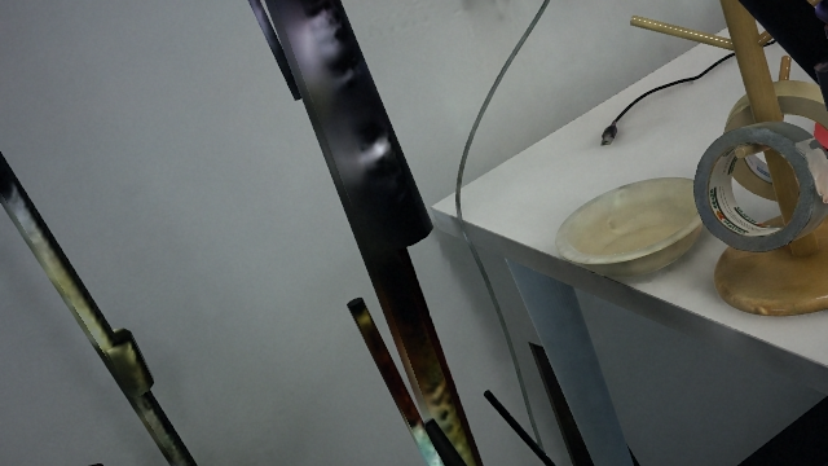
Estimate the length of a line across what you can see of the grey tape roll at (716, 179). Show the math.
Real size ≈ 10.5 cm
Edges: (760, 123), (760, 252)
Apparent size = 252 − 123 = 129 px
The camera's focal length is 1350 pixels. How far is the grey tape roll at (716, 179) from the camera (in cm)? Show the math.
Depth = focal length × real size ÷ apparent size = 1350 × 10.5 ÷ 129 = 109.9 cm
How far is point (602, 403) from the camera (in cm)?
169.2
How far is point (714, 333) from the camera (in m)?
1.18
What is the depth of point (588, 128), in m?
1.65
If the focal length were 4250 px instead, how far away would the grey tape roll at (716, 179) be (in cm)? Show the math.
Depth = focal length × real size ÷ apparent size = 4250 × 10.5 ÷ 129 = 345.9 cm
